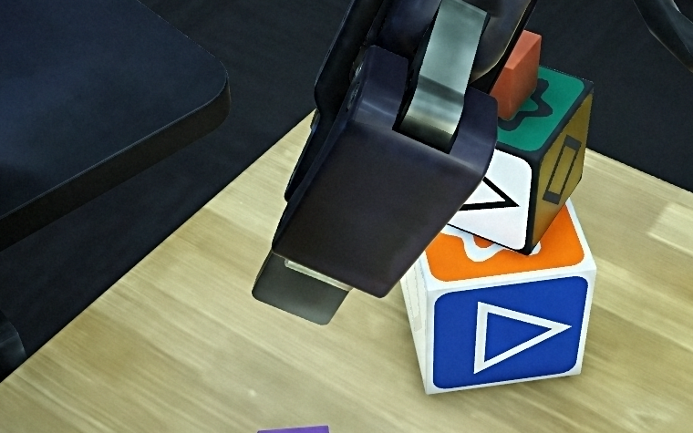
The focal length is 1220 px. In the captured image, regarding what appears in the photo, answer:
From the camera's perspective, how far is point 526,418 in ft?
1.719

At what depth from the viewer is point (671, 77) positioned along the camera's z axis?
1.849m

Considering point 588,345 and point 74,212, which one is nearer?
point 588,345

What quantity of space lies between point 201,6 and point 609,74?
673mm

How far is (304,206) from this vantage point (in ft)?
0.793

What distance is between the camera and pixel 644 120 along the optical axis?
1.781m

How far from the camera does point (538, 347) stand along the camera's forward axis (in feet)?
1.709

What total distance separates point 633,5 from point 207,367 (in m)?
1.579

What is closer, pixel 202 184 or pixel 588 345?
pixel 588 345

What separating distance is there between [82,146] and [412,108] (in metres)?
0.404

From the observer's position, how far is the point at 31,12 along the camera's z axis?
676 millimetres

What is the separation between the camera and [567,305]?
1.653 feet

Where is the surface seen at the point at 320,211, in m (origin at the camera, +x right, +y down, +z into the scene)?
(-0.005, -0.001, 0.241)

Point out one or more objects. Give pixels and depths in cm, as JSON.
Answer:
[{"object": "large puzzle cube", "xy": [479, 306], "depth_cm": 49.7}]

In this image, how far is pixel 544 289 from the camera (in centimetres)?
49.4

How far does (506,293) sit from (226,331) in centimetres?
14.1

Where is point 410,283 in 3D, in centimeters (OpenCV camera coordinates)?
(2.8, 2.9, 53.8)
